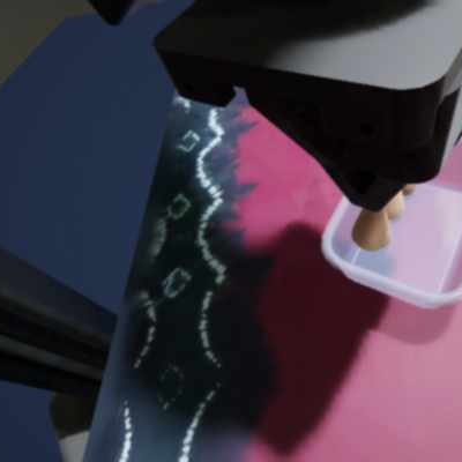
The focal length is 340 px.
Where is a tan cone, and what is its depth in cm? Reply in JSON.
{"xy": [372, 238], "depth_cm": 17.2}
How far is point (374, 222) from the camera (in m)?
0.166
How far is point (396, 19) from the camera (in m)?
0.061
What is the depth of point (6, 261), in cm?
42.0
